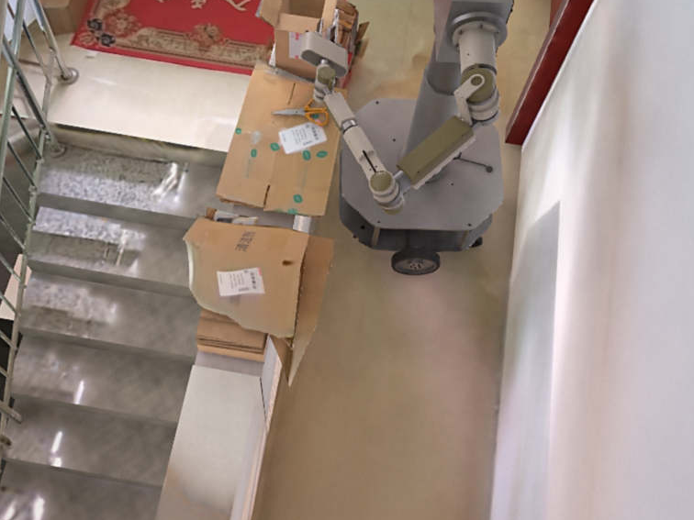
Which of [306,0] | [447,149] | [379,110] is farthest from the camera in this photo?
[379,110]

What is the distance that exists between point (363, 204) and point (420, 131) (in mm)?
388

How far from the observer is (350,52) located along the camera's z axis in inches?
142.58

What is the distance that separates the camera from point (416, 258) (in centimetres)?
327.8

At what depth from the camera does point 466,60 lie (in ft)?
7.200

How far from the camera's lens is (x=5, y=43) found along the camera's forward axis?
3049 mm

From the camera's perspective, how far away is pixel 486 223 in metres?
3.399

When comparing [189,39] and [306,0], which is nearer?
[306,0]

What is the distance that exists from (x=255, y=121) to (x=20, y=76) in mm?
1174

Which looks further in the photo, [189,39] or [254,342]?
[189,39]

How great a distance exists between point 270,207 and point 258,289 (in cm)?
32.5

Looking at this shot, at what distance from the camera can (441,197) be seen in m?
3.196

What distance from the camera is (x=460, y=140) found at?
2.198m

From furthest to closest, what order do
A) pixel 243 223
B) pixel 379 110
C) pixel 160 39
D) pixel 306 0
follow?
pixel 160 39, pixel 379 110, pixel 306 0, pixel 243 223

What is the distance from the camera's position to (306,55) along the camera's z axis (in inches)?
95.48

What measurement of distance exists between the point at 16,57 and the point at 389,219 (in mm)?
1559

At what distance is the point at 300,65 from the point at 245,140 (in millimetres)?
331

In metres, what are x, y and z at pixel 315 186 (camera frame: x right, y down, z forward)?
(-0.098, -0.228, 2.584)

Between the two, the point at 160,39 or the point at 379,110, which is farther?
the point at 160,39

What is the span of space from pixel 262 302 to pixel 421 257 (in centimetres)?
110.3

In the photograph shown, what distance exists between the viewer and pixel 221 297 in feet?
7.623

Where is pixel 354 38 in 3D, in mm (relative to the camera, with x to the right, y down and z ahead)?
(35, -997, 3737)

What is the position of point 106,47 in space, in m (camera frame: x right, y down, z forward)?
(-1.108, -0.983, 3.816)
